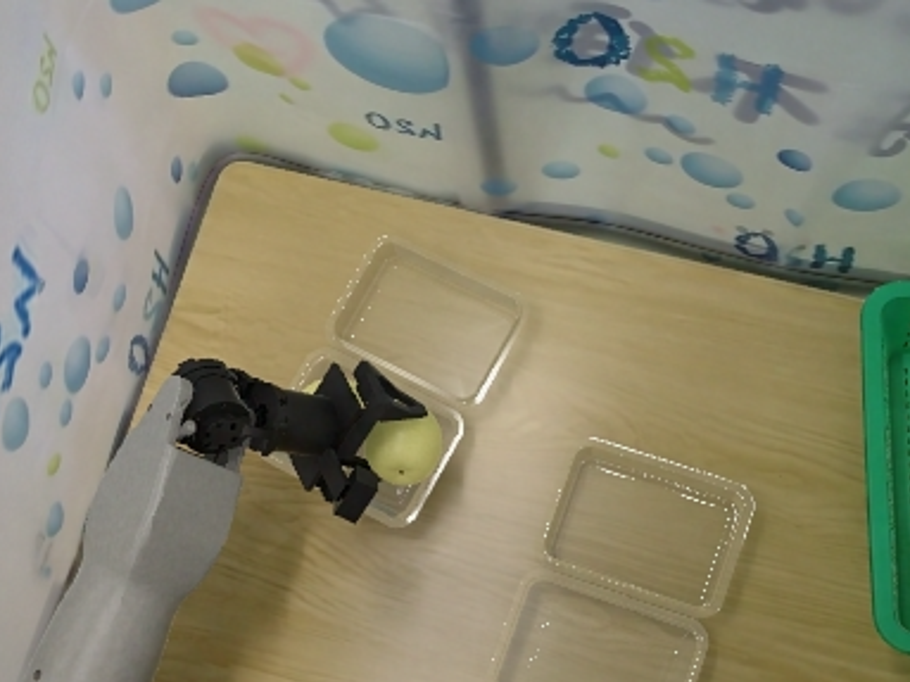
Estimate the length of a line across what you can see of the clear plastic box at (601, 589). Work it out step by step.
Actual span: about 15.8 cm
Edge pixels: (537, 568), (700, 622)
Span in pixels = sqrt((700 - 537)^2 + (622 - 568)^2) = 172 px
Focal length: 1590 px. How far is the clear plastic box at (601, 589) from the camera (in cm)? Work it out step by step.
Depth = focal length * actual span / span in pixels = 1590 * 15.8 / 172 = 146.1 cm
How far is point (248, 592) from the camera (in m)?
1.607
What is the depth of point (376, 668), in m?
1.560
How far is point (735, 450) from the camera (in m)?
1.554
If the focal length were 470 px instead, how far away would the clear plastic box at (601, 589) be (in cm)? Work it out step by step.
Depth = focal length * actual span / span in pixels = 470 * 15.8 / 172 = 43.2 cm
